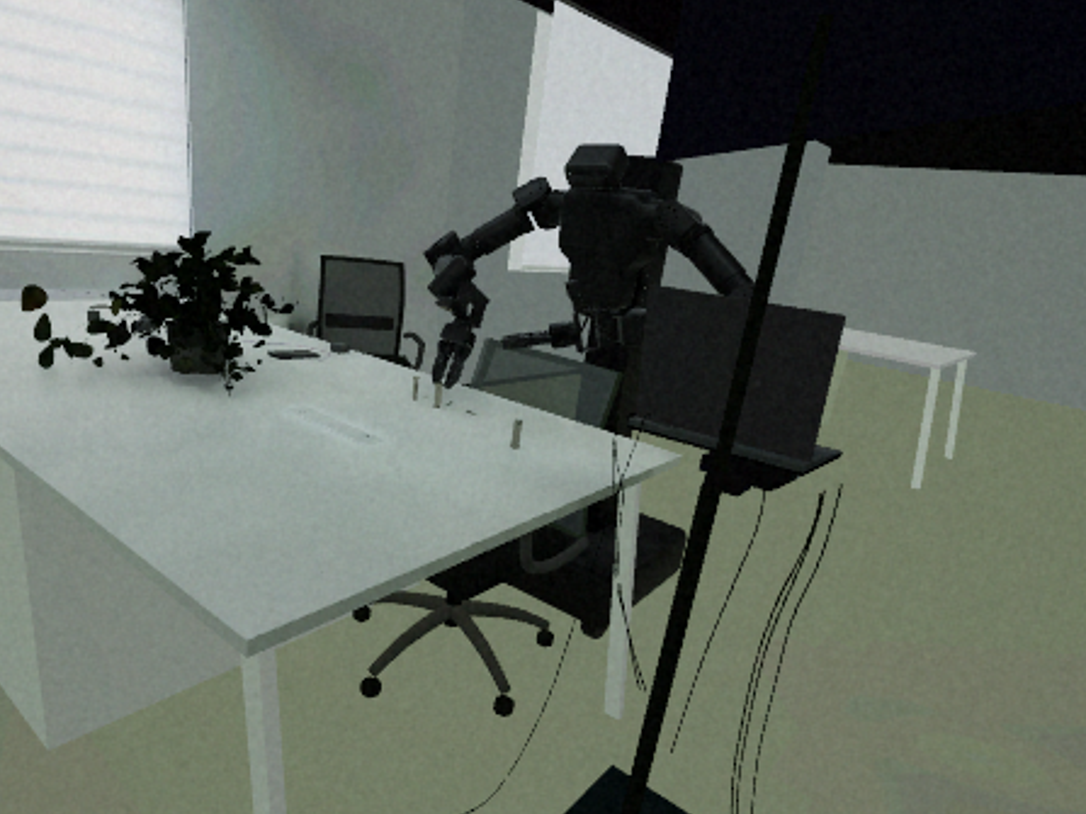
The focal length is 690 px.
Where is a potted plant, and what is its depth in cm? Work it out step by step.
Pixel: (205, 324)
Edge pixels: (172, 368), (207, 260)
Span in pixels = √((207 − 172)² + (368 − 260)²) = 114 px
Physical span ≈ 30.3 cm
Depth = focal length × physical span ÷ span in pixels = 690 × 30.3 ÷ 114 = 183.4 cm
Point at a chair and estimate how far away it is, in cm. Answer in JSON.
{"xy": [455, 611], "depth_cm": 195.2}
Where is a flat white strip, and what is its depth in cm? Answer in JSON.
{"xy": [351, 433], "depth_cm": 152.7}
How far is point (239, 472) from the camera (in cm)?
125.4
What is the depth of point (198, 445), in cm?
135.5
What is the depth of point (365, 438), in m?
1.508
